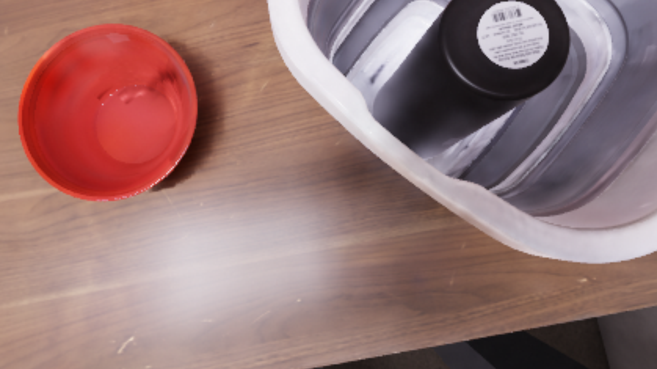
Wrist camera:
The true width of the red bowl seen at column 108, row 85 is 16.0 cm.
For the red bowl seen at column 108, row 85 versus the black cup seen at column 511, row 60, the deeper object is the red bowl.
